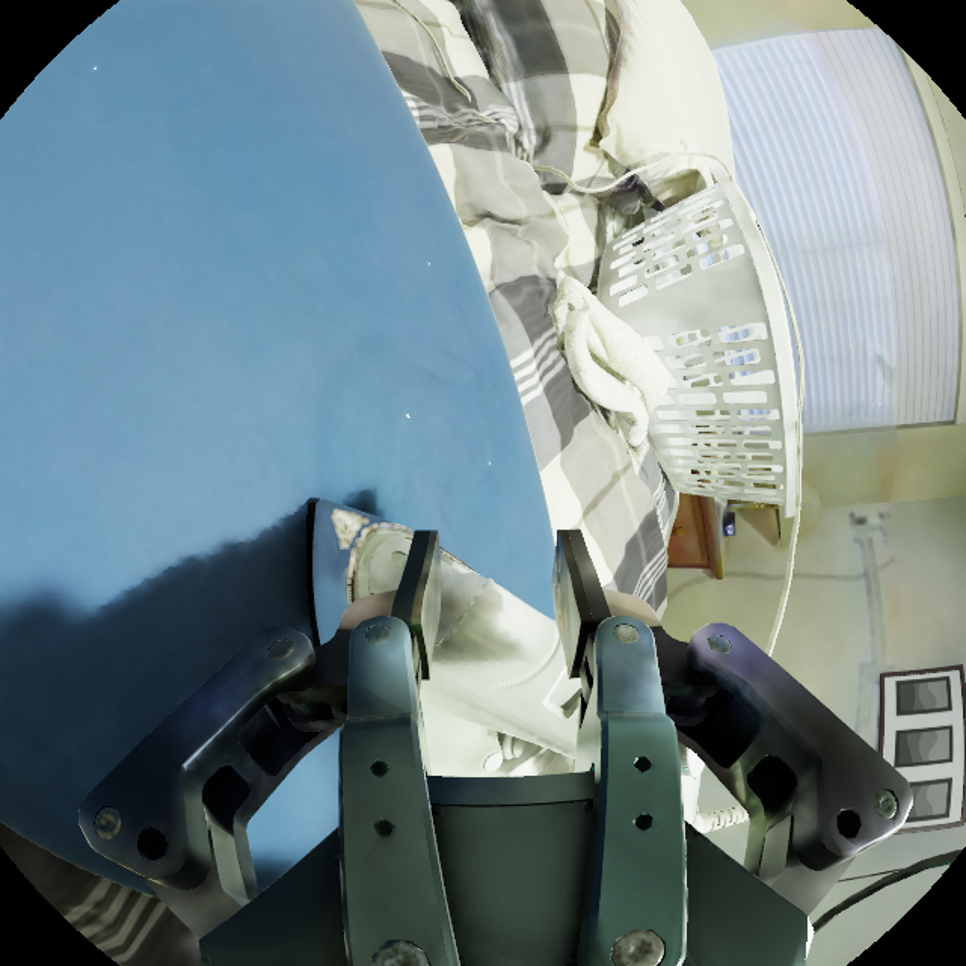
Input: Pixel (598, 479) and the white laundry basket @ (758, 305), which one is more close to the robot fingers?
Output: pixel (598, 479)
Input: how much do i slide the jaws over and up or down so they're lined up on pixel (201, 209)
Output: left: 0.105m; up: 0.114m
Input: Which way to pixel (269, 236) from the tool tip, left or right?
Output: left
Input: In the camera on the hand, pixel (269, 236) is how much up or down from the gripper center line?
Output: up: 0.101m
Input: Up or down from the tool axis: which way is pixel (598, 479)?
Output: down
